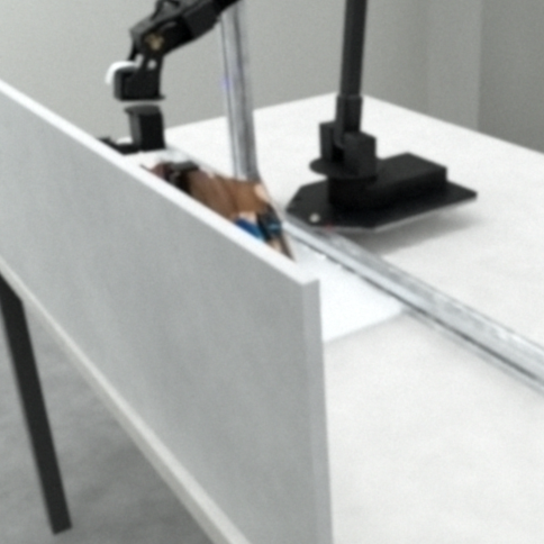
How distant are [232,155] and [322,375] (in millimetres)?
776

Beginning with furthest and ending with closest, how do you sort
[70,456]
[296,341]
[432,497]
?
[70,456]
[432,497]
[296,341]

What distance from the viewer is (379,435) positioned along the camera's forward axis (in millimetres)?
791

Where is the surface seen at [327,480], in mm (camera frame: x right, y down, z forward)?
(35, 130, 554)

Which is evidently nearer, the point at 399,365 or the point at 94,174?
the point at 94,174

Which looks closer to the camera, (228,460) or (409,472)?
(228,460)

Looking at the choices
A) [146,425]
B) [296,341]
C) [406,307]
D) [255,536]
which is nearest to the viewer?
[296,341]

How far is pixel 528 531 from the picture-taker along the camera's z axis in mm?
669

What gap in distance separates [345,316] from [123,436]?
1.218 metres

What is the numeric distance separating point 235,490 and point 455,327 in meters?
0.341

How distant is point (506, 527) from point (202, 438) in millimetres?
244

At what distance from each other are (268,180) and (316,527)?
2.961 ft

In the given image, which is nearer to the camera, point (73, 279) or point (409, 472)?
point (409, 472)

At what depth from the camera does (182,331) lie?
67.5 centimetres

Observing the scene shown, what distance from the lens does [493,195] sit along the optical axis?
129.2 cm

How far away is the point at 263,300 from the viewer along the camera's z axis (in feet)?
1.762

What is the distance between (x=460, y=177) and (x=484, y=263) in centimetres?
31.2

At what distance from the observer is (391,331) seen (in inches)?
37.69

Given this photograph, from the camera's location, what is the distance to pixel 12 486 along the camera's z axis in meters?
1.941

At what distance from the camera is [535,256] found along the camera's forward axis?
3.599ft

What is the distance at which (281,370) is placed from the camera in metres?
0.543

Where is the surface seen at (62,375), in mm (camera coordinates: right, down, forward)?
(-542, 270, 2336)

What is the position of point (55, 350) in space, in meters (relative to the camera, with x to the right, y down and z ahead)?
(-0.589, 0.213, 2.461)
